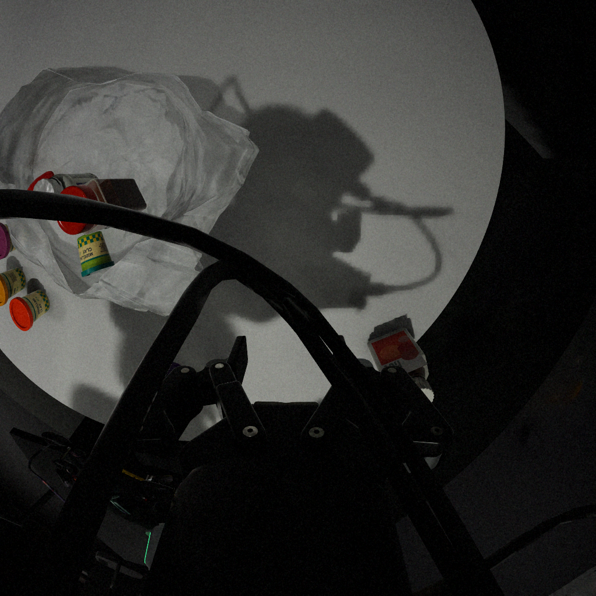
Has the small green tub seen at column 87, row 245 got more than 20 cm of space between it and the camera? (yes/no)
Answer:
Yes.
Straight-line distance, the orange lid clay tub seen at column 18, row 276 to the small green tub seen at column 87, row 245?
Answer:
~18.9 cm.
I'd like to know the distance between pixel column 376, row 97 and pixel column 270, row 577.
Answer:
~36.1 cm.
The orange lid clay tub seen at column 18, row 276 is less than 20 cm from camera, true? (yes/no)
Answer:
No.
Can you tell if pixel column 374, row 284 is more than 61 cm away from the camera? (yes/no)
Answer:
No.
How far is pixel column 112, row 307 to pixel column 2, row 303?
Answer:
~19.7 cm.
